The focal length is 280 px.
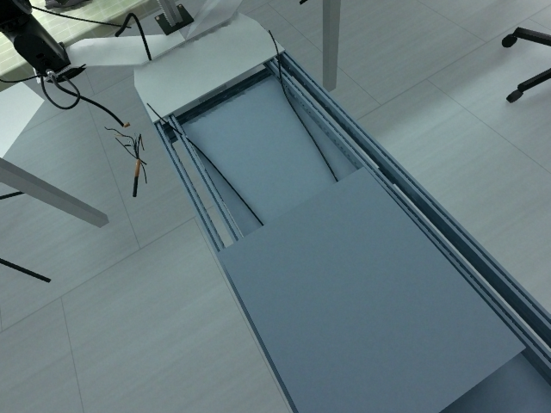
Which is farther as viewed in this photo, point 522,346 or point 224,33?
point 224,33

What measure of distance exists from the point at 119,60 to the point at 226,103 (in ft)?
0.95

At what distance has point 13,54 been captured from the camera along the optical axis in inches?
27.14

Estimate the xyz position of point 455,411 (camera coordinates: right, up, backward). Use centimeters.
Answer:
(20.9, -23.8, -32.2)

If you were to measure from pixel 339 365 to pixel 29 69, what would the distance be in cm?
92.6

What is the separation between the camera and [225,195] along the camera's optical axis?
48.8cm

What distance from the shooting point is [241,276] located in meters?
0.34

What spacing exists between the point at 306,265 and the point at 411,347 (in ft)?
0.45

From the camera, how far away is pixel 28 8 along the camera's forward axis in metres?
0.56

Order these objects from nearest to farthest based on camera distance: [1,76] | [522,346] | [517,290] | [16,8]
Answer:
[522,346] < [517,290] < [16,8] < [1,76]

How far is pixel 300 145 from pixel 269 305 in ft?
0.97

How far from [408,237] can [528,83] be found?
136.3 centimetres

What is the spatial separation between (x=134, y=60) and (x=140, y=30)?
6.5cm

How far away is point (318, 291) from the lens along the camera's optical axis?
1.068ft

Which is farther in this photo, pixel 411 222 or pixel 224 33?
pixel 224 33

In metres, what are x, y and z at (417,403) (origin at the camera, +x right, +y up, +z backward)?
(0.139, -0.193, -0.271)

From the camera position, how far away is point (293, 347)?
30.5 centimetres

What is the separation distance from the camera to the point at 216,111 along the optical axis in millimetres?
574

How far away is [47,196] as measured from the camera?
1.05m

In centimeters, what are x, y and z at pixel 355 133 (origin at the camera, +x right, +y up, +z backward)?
(13.8, 12.6, -48.2)

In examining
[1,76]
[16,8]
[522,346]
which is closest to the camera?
[522,346]

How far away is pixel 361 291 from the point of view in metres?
0.32

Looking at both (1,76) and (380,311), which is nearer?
(380,311)
